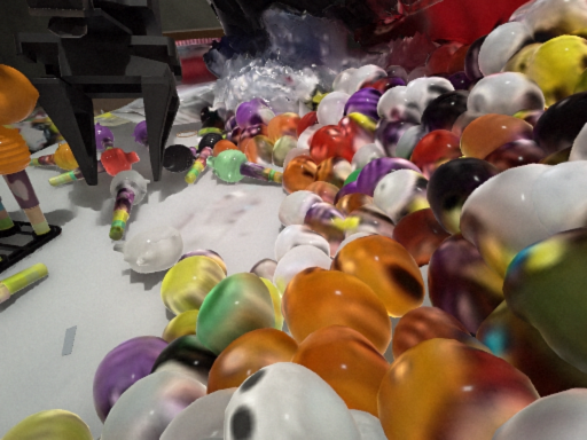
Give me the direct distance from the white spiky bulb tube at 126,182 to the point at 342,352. 24.5 centimeters
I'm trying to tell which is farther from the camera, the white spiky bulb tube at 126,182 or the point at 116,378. the white spiky bulb tube at 126,182
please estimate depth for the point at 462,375 6.3 centimeters
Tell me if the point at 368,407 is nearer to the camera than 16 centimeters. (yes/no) yes
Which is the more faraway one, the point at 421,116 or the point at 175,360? the point at 421,116
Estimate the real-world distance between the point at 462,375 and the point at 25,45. 30.6 centimeters
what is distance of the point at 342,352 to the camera 8.5 centimeters
